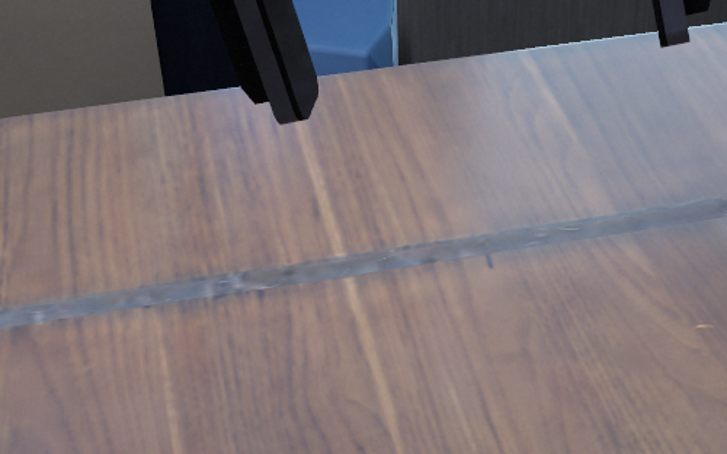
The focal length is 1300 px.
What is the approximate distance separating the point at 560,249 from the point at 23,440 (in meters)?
0.317

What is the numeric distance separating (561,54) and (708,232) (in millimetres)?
225

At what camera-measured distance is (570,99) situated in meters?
0.892

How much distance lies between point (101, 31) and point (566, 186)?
142.7 cm

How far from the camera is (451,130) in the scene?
86.6cm

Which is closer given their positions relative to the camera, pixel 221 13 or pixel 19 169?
pixel 221 13

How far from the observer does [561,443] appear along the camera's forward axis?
2.088 feet

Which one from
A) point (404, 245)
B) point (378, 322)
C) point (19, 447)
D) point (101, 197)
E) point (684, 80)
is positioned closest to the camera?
point (19, 447)

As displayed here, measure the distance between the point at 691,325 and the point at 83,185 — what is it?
1.269 feet

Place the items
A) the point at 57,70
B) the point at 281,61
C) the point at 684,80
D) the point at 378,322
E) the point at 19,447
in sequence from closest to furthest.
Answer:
the point at 281,61, the point at 19,447, the point at 378,322, the point at 684,80, the point at 57,70

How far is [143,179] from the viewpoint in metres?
0.833

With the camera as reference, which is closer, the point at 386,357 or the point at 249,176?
the point at 386,357

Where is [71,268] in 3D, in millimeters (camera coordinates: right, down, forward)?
(-169, 24, 763)

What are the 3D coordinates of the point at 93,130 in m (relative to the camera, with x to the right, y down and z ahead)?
(-0.181, -0.065, 0.882)

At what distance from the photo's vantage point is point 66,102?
2.158m

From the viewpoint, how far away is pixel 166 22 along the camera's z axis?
2137 millimetres

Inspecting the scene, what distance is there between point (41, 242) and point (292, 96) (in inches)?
20.02

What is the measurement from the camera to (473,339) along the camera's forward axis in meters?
0.700

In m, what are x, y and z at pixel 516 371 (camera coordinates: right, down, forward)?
(0.081, 0.076, 0.678)

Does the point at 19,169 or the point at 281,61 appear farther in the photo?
the point at 19,169

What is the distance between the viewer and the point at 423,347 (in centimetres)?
69.7

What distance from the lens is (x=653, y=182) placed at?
0.810 meters

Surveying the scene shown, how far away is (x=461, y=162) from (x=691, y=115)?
16.6 cm
